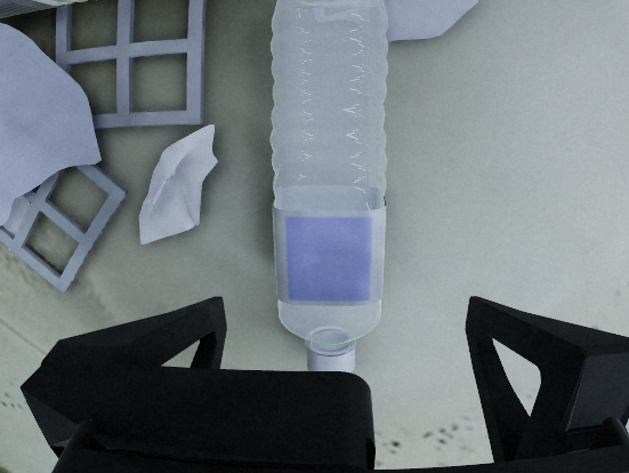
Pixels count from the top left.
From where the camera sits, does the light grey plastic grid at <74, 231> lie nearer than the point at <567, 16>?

no

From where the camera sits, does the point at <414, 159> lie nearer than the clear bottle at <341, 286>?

no

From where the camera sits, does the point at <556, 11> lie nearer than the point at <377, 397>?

yes

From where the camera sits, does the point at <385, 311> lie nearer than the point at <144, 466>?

no

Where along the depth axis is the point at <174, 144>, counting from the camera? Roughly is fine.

23 centimeters

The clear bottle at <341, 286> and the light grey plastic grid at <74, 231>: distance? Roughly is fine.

17 centimeters

